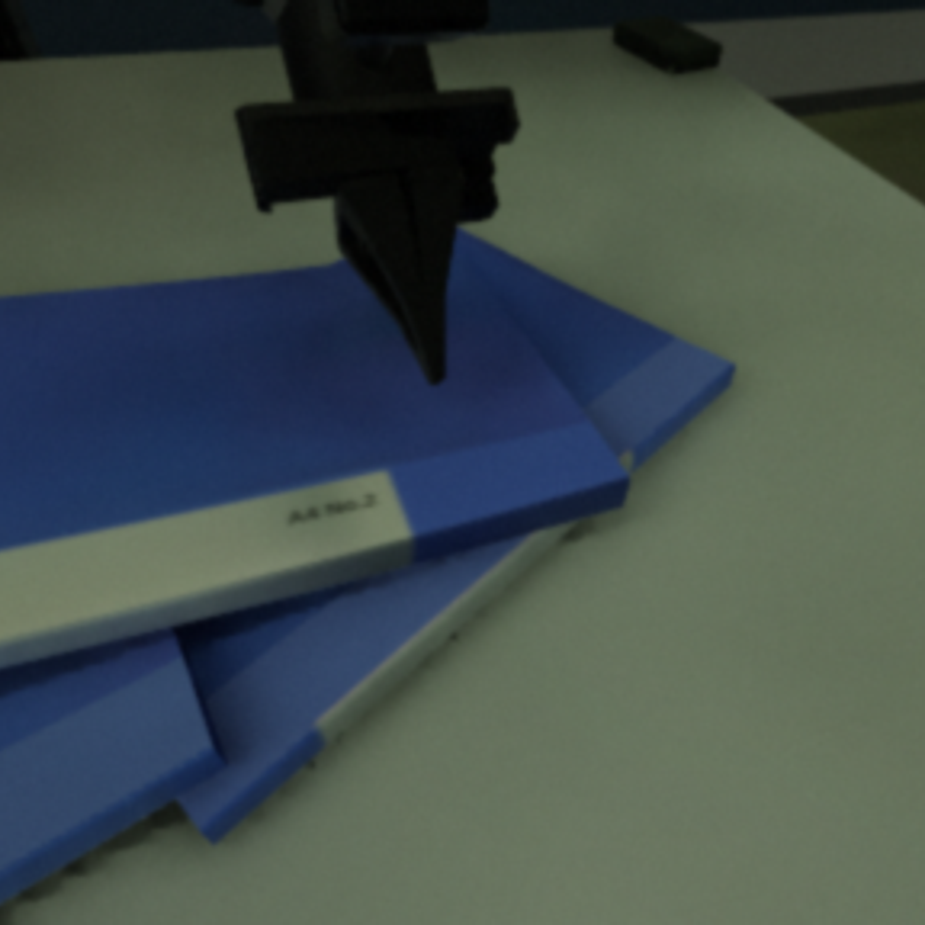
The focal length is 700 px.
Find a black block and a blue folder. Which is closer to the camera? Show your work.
Black block: pixel (701, 52), depth ≈ 71.0 cm
Blue folder: pixel (284, 666), depth ≈ 24.6 cm
Comparison: 24.6 < 71.0
Closer: blue folder
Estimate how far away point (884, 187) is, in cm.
58.3
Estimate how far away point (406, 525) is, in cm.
26.1
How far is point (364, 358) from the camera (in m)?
0.338
